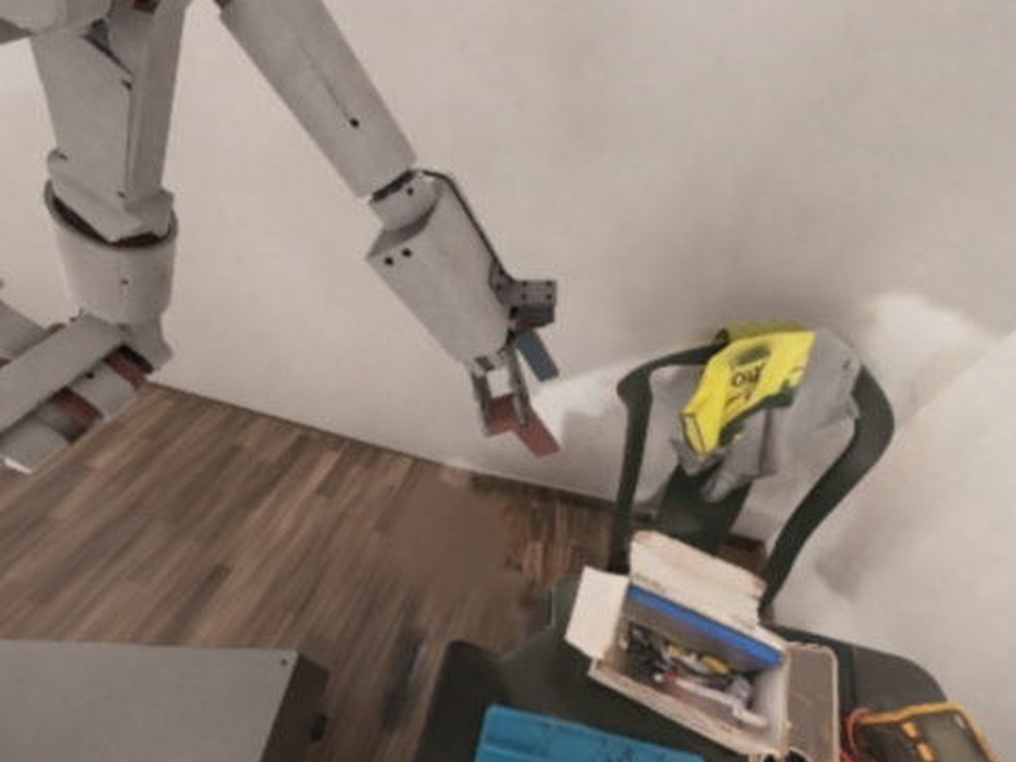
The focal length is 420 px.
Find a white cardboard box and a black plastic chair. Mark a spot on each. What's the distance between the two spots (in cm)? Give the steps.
White cardboard box: at (737, 603), depth ≈ 49.7 cm
Black plastic chair: at (819, 498), depth ≈ 77.8 cm
Offset in the image plane ≈ 28.6 cm
Depth offset = 77.8 − 49.7 = 28.1 cm
Straight-line distance = √(offset in the image plane² + depth offset²) = √(28.6² + 28.1²) = 40.1 cm
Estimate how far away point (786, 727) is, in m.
0.40
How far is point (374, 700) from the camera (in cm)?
104.8
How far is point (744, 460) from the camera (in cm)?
78.1
